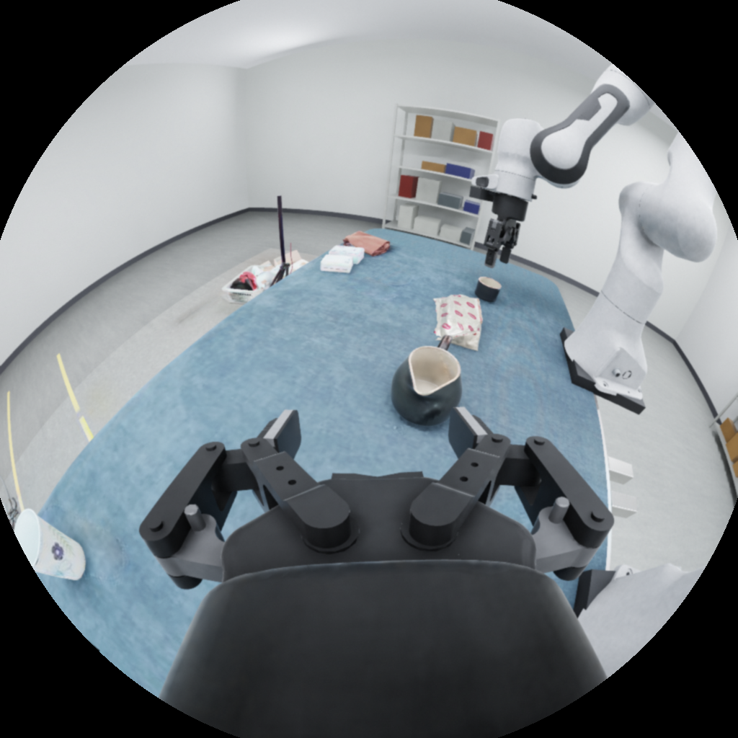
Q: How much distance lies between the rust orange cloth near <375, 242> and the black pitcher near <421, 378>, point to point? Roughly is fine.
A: 52 centimeters
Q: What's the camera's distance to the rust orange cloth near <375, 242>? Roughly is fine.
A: 72 centimeters
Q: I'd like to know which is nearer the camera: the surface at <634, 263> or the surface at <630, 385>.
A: the surface at <634, 263>
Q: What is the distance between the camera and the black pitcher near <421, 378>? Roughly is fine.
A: 37 centimeters
